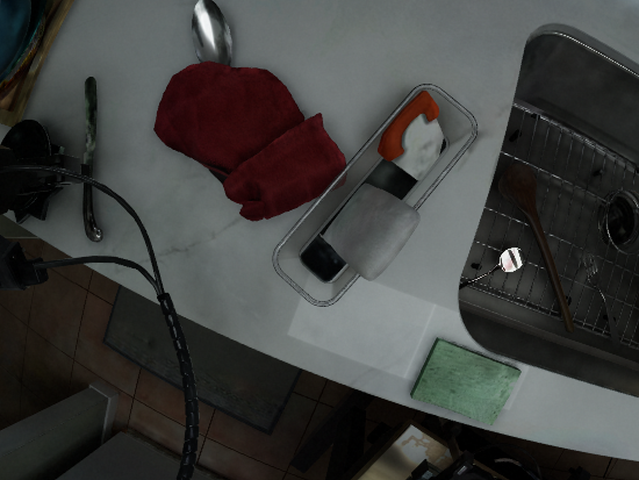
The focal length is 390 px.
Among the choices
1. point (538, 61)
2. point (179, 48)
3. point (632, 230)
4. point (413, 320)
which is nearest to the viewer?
point (413, 320)

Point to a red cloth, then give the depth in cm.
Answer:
[244, 149], 37.2 cm

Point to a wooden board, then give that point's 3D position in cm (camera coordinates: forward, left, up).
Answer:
(8,117), at (44.4, 48.4, 18.7)

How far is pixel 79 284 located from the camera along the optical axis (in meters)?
1.438

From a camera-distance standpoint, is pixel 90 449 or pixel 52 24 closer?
pixel 52 24

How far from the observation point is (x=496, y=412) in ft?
1.209

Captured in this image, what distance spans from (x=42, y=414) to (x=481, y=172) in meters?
1.532

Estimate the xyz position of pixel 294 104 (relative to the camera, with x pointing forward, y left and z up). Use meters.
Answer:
(0.387, 0.026, 0.142)

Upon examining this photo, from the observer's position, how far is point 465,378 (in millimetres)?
373

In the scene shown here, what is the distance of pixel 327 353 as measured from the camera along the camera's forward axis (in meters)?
0.401

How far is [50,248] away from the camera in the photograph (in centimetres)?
145.9

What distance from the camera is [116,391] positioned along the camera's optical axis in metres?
1.419

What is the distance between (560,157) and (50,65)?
873 millimetres

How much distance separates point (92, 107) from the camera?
43.3cm

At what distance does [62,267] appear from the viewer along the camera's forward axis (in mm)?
1450

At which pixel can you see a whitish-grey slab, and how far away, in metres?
(373, 227), 0.310 metres

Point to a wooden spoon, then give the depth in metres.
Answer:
[516,190], 0.574 metres

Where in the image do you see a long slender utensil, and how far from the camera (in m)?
(88, 85), 0.434 m

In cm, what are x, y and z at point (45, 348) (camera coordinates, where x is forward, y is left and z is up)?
(146.7, 129.2, -52.2)

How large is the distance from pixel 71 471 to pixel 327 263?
4.422 feet

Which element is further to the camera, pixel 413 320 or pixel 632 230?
pixel 632 230

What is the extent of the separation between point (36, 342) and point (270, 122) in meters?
1.815
